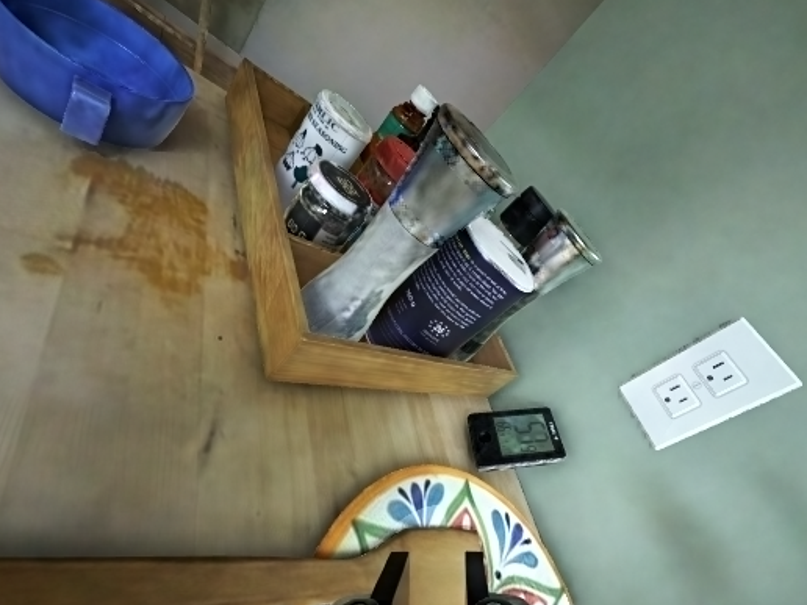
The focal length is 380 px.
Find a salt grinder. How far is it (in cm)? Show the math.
Pixel: (340, 297)
Endpoints: (340, 257), (386, 301)
Span in the image = √((386 - 340)² + (301 - 257)²) = 64 px
Physical span ≈ 4.3 cm
Depth = focal length · physical span / span in the image = 380 · 4.3 / 64 = 25.5 cm
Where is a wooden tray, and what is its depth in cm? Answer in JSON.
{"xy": [312, 355], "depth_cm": 25.9}
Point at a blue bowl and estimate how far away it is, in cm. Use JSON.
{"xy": [69, 44], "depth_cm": 29.6}
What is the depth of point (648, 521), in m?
0.335
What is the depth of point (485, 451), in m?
0.367
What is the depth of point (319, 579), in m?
0.197
